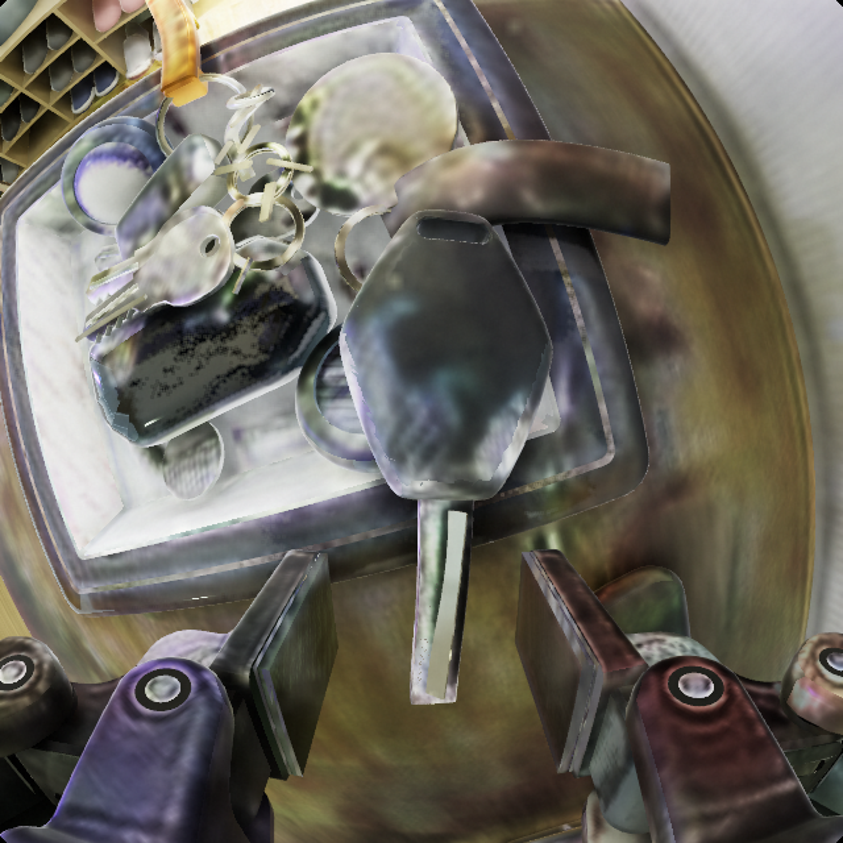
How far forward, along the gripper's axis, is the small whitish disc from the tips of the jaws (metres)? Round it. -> 0.02 meters
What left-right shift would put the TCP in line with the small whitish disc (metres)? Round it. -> Left 0.06 meters
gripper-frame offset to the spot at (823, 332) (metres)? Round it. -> Right 0.13 meters, then up 0.06 meters, then forward 0.02 meters
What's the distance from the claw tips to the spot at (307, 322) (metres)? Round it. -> 0.06 meters
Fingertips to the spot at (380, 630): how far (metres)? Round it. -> 0.04 meters
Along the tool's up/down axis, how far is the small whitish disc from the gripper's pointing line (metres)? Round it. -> Up 0.02 meters
